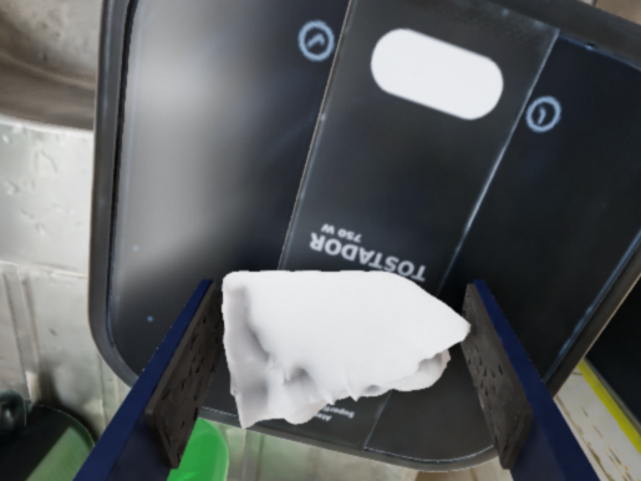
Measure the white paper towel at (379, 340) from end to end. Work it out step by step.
Actual size: about 7.5 cm
Endpoints: (225, 351), (467, 334)
Apparent size = sqrt((467 - 225)^2 + (351 - 334)^2) = 243 px
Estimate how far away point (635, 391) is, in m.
0.648
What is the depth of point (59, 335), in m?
0.250
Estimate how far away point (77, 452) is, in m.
0.264
